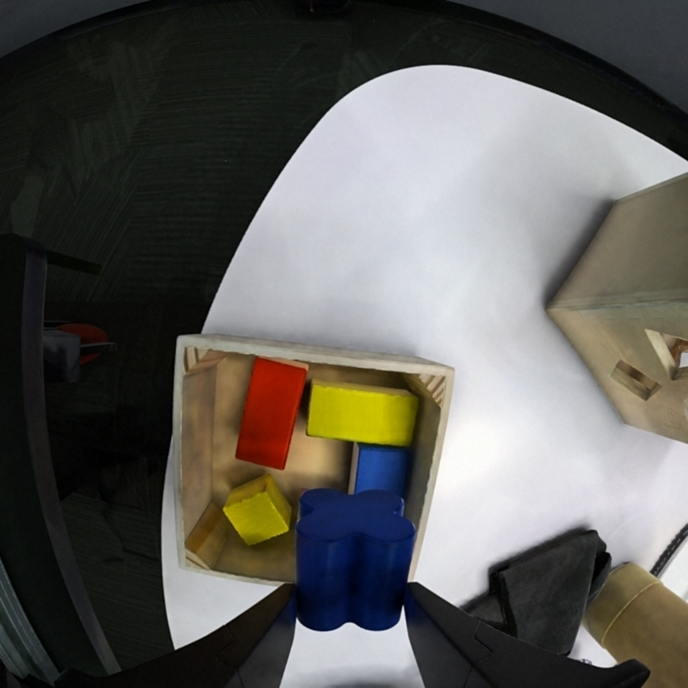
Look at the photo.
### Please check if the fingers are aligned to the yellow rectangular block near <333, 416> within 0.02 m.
no

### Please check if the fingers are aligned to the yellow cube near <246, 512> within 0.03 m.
no

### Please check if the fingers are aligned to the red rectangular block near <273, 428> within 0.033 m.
no

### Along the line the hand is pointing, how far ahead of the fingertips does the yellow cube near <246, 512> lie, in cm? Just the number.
8.9

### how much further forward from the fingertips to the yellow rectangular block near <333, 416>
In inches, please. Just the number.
3.7

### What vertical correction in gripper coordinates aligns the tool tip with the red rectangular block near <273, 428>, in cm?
3.0 up

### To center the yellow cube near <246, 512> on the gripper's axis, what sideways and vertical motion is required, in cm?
6.1 to the left; 2.2 down

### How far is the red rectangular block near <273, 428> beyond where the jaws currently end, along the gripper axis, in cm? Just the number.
9.1

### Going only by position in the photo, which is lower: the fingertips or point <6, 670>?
point <6, 670>

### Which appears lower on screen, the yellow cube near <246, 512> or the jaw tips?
the jaw tips

